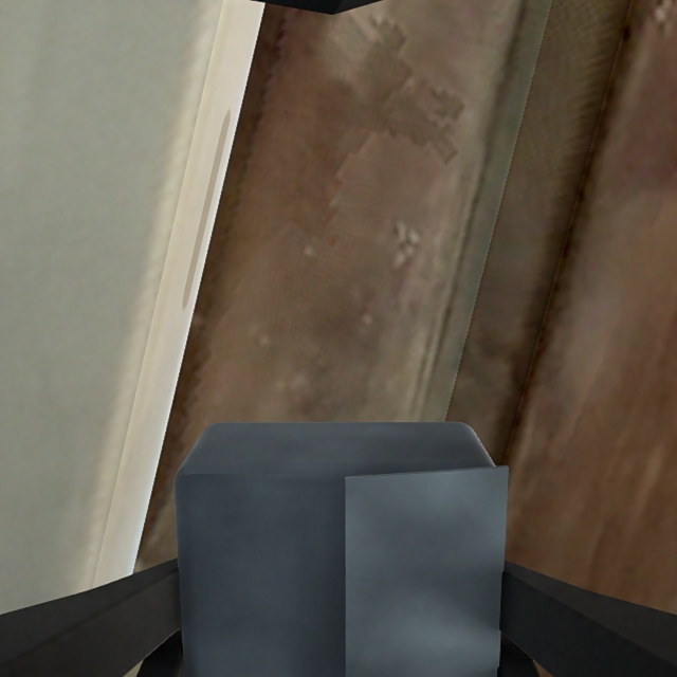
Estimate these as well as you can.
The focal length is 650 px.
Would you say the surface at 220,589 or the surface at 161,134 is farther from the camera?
The surface at 161,134
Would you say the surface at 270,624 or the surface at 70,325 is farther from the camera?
The surface at 70,325
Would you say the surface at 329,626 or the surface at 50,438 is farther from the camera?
The surface at 50,438
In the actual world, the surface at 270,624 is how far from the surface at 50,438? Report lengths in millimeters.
About 74 mm
